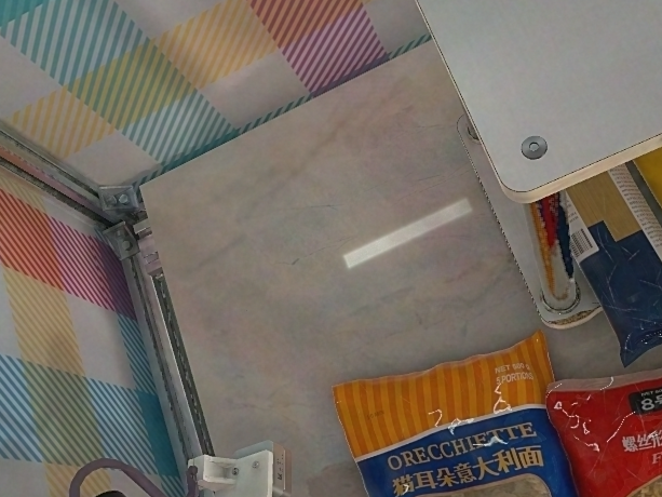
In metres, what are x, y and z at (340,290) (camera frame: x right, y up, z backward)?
(0.009, -0.039, -0.767)

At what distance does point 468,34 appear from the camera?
1.350ft

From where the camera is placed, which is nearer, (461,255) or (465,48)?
(465,48)

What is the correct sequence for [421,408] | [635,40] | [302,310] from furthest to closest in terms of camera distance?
[302,310]
[421,408]
[635,40]

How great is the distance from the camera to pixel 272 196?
81.8cm

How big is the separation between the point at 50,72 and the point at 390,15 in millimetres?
312

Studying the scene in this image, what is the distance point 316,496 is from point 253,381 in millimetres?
121

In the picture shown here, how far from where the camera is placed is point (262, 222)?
0.81 meters

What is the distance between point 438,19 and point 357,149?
1.271 feet

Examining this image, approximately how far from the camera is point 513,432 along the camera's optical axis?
0.63 metres

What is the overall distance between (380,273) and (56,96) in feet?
1.07

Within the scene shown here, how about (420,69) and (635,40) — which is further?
(420,69)

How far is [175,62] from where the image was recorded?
2.454 ft

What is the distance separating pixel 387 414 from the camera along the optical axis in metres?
0.67

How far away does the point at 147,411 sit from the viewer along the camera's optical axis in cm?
82.4

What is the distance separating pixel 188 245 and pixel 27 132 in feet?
0.59

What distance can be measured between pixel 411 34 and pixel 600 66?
0.46 metres

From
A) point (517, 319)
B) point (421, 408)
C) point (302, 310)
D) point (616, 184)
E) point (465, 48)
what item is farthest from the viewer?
point (302, 310)

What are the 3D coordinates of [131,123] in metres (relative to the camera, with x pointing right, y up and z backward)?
(-0.191, 0.119, -0.803)

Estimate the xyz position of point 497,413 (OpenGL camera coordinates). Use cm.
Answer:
(12.9, -12.8, -63.9)

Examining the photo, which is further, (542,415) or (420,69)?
(420,69)

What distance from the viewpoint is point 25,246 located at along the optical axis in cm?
74.7

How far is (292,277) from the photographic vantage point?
786 millimetres
